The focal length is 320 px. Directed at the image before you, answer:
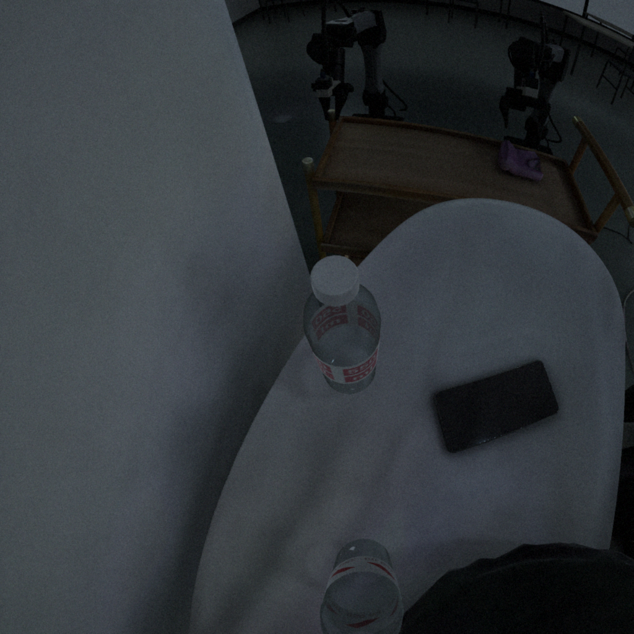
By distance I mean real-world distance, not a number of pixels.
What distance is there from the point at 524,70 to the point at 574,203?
33.9 cm

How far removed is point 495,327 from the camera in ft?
1.248

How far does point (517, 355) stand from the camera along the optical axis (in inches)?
14.14

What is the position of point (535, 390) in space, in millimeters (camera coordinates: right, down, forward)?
(269, 90, 326)

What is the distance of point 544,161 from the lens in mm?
643

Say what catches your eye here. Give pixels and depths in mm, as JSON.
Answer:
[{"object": "clear red-diamond-label bottle", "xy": [376, 608], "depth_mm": 140}, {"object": "dark mobile phone", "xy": [488, 416], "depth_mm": 325}, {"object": "purple folded cloth", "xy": [520, 158], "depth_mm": 604}]

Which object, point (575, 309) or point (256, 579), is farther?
point (575, 309)

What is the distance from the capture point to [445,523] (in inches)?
11.43

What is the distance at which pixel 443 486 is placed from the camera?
310 millimetres

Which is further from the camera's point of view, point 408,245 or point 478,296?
point 408,245

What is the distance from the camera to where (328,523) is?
0.310 m

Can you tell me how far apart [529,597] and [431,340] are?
308 millimetres

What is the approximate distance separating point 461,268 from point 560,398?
0.229 metres

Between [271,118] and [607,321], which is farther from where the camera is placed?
[271,118]

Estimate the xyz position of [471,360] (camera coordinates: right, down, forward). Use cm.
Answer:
(19.2, 5.4, 36.8)

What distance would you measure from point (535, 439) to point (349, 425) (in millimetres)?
235

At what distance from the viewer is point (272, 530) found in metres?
0.313

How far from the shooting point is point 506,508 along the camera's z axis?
0.283 metres
